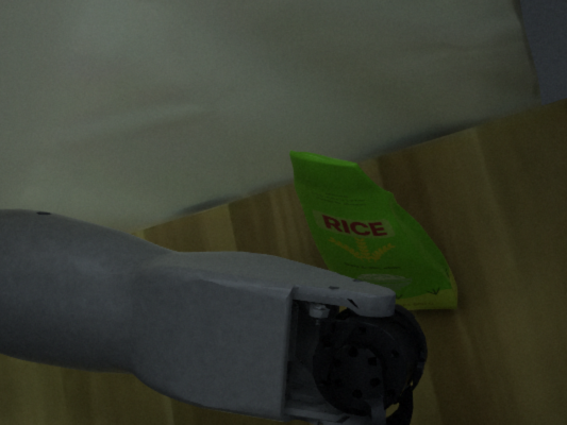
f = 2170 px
[request] Given point column 484, row 139 and point column 279, row 403, return the one closer to the camera.
[reply] point column 279, row 403
[request] What's the as-the-crow-flies distance from point column 476, row 316 to the green rice bag at column 386, row 234?
[reply] 15 cm
[request] Find the depth of the green rice bag at column 386, row 234.
[reply] 171 cm
